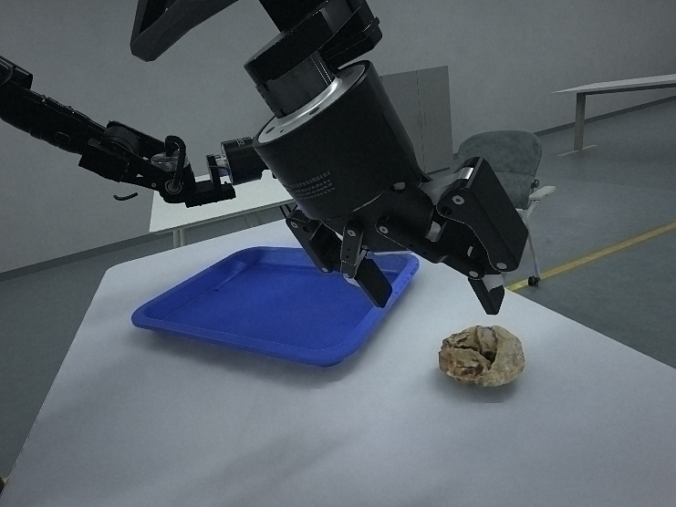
Can you tell if the spot at pixel (94, 140) is more than 54 in away from the camera?
A. No
B. Yes
A

How far is the spot at pixel (417, 470) to the spot at pixel (94, 140)?
A. 76.9 in
B. 22.7 in
C. 41.8 in
B

distance from the spot at pixel (310, 253) to the spot at pixel (225, 179)?
A. 73.0 in
B. 104.1 in
A

Is the spot at pixel (225, 179) less than 56 in away from where the picture was taken?
A. No
B. Yes
A

So how far is the spot at pixel (123, 319) from the spot at pixel (357, 261)?
A. 21.3 in
B. 13.8 in
A

How far is the spot at pixel (123, 319) from where the picture was taken?
A. 25.7 in
B. 43.5 in
A

